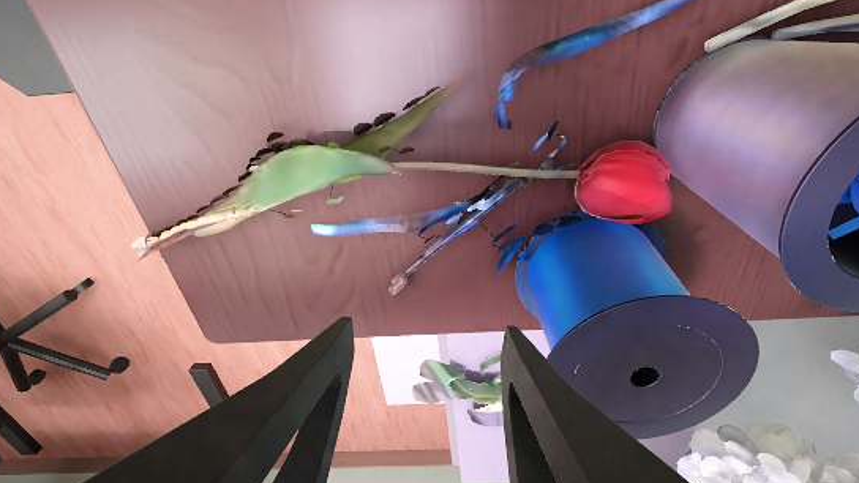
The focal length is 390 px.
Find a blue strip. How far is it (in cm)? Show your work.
Location: (379, 226)
Edges: (325, 235), (494, 201)
Span in the image = √((494 − 325)² + (235 − 201)²) = 172 px
True span ≈ 10.8 cm
Depth = focal length × true span / span in the image = 390 × 10.8 / 172 = 24.5 cm
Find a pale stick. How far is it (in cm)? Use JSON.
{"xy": [845, 22], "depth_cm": 17.5}
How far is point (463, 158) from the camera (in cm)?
21.9
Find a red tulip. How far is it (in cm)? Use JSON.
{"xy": [611, 190], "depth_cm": 19.0}
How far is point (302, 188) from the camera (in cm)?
21.1
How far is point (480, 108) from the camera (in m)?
0.20
